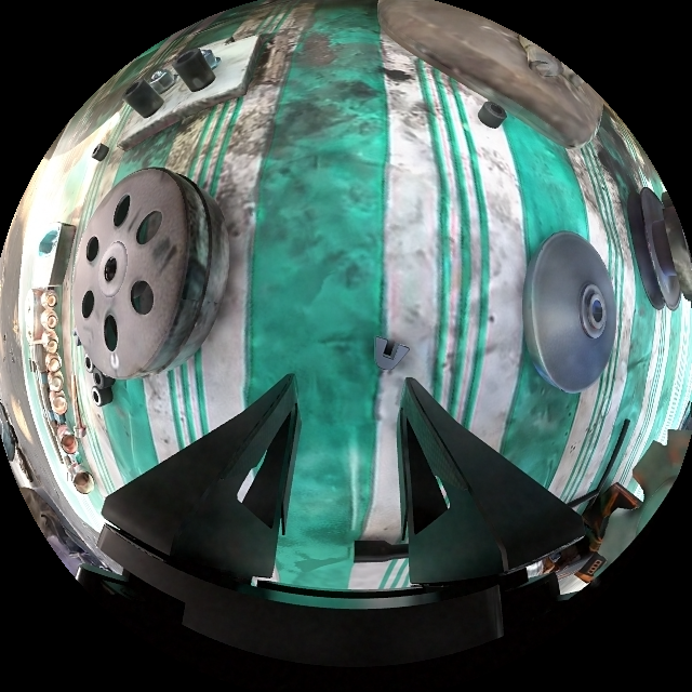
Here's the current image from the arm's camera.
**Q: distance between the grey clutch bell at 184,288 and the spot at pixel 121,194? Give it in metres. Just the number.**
0.096

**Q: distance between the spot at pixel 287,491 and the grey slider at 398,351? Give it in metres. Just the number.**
0.081

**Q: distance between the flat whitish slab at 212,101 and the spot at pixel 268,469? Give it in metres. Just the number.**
0.252

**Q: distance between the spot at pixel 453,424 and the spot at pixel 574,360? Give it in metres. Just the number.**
0.130

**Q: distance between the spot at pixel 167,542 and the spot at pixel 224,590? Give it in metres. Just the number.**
0.013

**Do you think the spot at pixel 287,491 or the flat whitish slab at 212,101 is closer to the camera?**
spot at pixel 287,491

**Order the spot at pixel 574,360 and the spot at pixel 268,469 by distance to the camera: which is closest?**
spot at pixel 268,469

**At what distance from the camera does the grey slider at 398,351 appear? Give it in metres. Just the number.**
0.119

